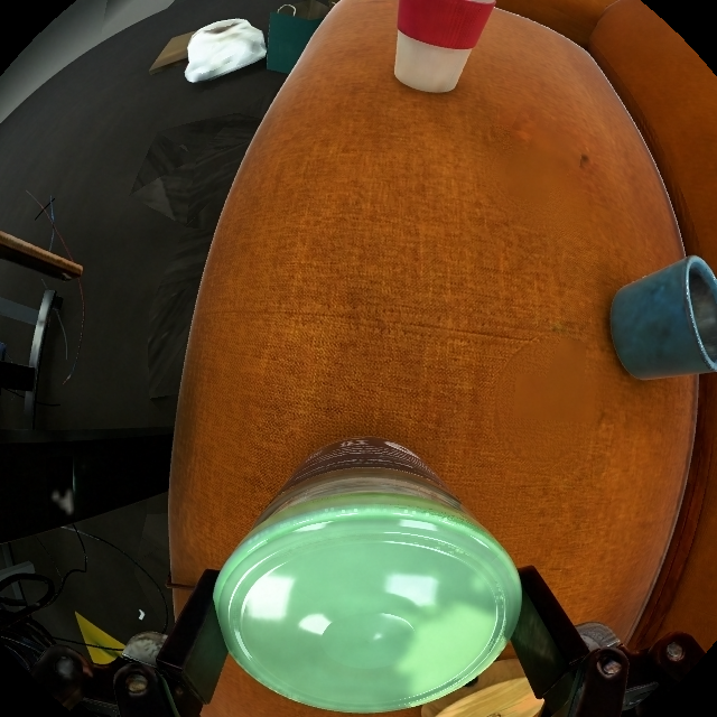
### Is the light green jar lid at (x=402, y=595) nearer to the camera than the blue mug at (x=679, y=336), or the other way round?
the light green jar lid

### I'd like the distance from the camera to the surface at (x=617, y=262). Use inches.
8.1 inches

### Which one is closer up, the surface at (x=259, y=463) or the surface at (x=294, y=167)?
the surface at (x=259, y=463)

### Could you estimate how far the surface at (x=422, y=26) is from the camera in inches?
6.1 inches

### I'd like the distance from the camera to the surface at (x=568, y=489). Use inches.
7.2 inches

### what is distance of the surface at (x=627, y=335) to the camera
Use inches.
6.8 inches

